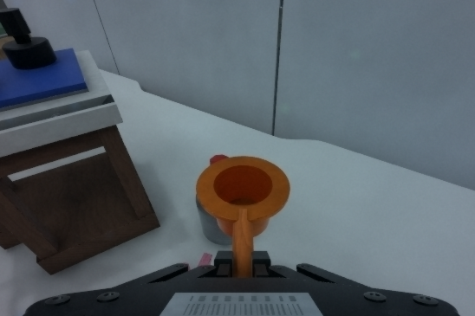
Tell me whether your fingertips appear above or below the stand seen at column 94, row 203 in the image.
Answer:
below
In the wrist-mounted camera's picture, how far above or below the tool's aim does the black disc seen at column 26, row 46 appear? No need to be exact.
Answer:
up by 15 centimetres
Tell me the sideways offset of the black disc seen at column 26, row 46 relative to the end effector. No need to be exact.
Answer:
left by 16 centimetres
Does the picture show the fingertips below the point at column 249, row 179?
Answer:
yes
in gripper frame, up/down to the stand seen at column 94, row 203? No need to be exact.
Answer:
up by 3 centimetres
